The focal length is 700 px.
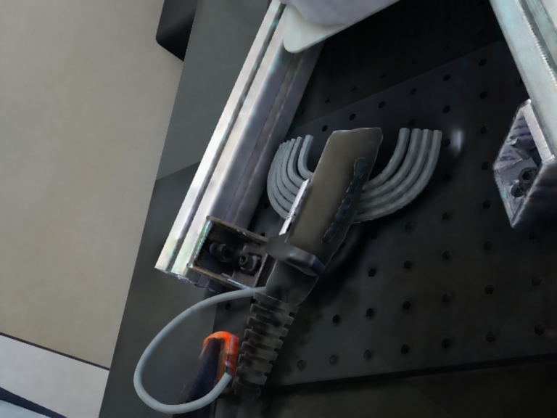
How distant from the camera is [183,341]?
0.542 m

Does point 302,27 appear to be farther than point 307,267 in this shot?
Yes

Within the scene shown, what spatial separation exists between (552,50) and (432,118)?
3.75 inches

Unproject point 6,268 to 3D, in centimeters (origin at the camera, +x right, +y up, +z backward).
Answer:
(-47.5, -10.3, -121.9)

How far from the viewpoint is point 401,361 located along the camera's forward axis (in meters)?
0.383

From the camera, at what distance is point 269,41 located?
56.0 centimetres

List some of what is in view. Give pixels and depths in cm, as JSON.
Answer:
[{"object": "handheld enabling switch", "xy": [325, 194], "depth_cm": 43.2}]

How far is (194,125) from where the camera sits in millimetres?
679

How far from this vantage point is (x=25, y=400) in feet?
0.577

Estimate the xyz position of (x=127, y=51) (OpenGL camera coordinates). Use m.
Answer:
(-0.336, 0.351, -1.555)

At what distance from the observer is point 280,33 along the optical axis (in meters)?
0.538

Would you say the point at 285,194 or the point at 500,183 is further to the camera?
the point at 285,194

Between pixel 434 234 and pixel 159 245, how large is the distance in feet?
0.979

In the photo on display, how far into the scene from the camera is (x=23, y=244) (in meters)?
1.255

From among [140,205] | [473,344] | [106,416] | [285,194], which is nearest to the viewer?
[473,344]

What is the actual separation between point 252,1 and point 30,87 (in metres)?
0.783

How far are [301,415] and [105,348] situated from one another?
0.970 m

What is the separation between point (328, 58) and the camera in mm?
552
